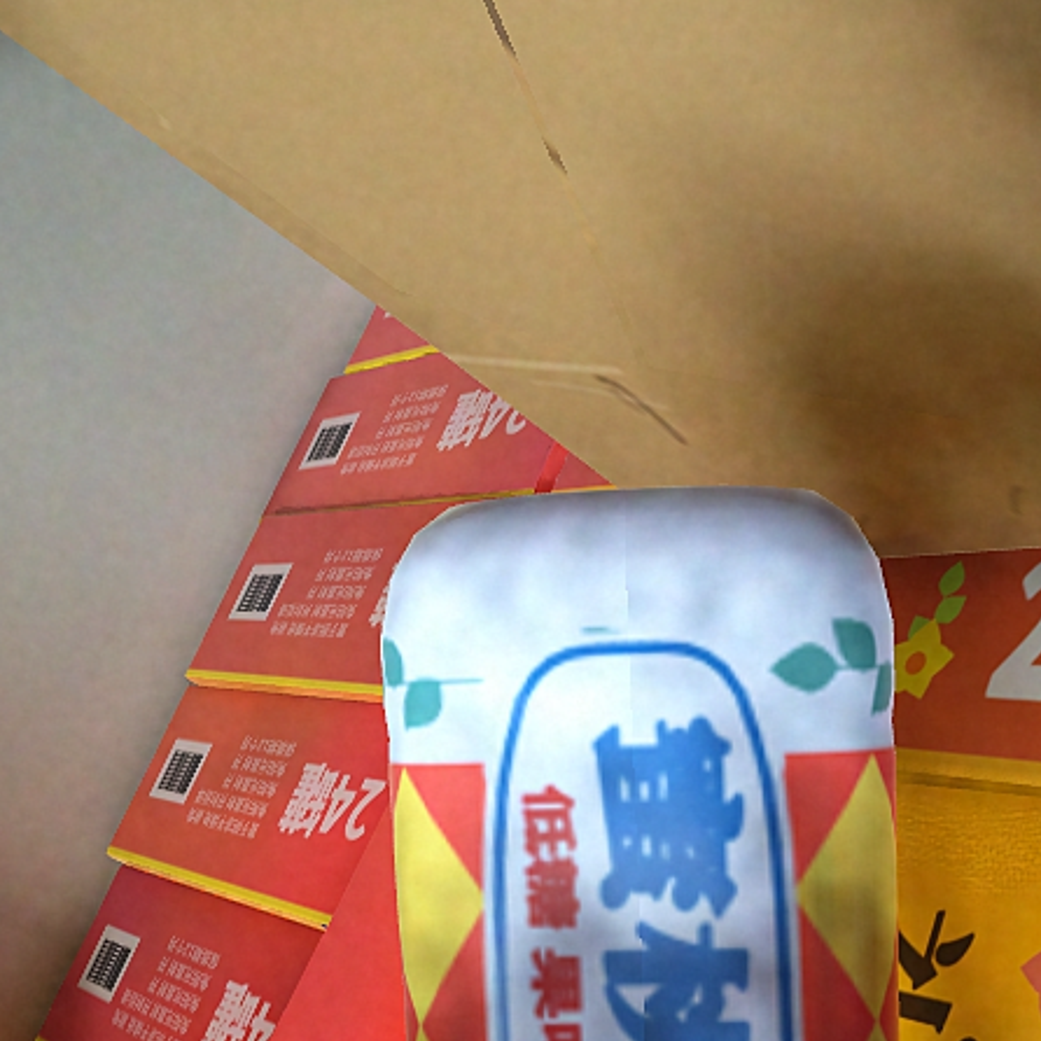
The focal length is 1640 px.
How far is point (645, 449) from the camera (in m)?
0.471
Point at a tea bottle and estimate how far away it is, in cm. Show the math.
Position in the image: (573, 773)
Endpoints: (397, 878), (895, 868)
Size in the image = √((895 - 397)² + (878 - 868)²) = 498 px
Real size ≈ 5.3 cm
Depth = focal length · real size / size in the image = 1640 · 5.3 / 498 = 17.5 cm
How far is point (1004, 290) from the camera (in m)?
0.332
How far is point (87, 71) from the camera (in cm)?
40.3
